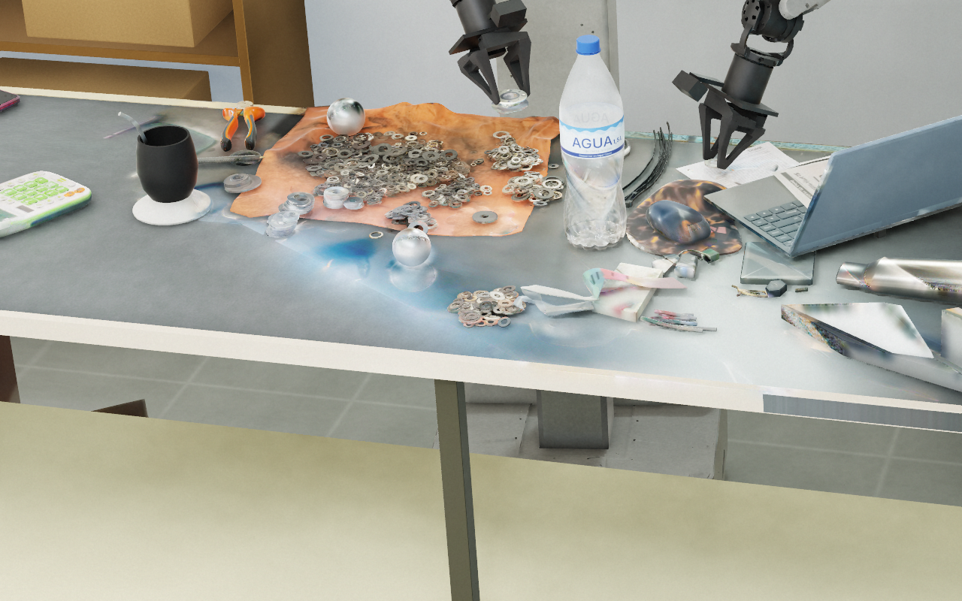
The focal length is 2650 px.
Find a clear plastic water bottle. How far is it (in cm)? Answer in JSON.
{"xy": [587, 96], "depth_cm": 339.0}
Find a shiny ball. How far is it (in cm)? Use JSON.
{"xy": [415, 246], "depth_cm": 345.7}
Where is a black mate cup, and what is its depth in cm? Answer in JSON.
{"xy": [170, 167], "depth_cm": 361.8}
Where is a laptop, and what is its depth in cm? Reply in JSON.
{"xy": [850, 189], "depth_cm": 332.3}
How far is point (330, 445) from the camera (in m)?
4.074
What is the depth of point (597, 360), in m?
3.235
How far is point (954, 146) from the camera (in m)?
3.358
